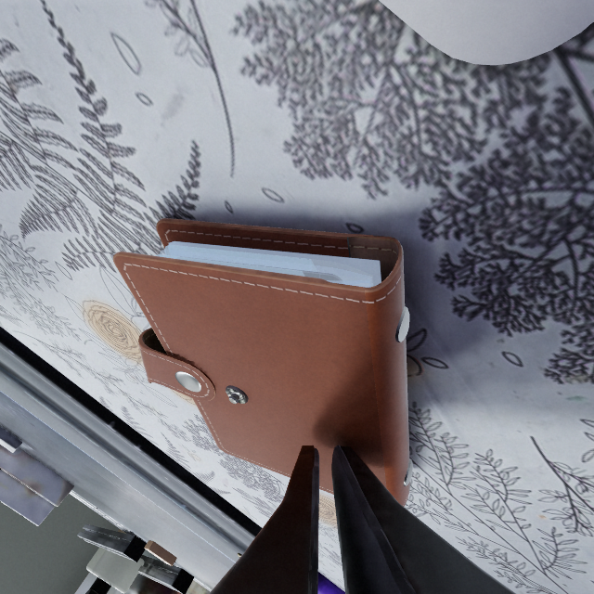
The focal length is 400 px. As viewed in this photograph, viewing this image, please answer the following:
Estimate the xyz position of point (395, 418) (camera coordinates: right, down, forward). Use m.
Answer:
(0.026, 0.032, 0.106)

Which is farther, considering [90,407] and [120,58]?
[90,407]

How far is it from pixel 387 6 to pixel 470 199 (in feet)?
0.118

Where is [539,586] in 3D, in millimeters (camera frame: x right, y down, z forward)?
(105, 125, 172)

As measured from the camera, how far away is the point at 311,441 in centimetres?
12.8

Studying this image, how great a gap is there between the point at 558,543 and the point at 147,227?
0.593ft

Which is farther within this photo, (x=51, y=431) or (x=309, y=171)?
(x=51, y=431)

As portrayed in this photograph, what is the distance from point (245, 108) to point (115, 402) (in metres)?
0.231

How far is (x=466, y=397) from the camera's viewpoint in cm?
11.4

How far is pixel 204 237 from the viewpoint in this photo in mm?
113

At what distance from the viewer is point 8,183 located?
14.2cm

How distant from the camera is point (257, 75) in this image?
0.079 meters

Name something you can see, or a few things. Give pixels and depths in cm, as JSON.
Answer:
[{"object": "card holder", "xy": [237, 300], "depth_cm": 9.6}]

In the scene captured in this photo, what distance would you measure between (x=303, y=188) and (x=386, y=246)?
23 millimetres

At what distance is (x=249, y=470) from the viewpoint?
0.233m

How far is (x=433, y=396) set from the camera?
0.392 feet

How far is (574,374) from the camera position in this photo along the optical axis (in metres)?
0.093

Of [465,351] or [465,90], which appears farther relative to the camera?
[465,351]
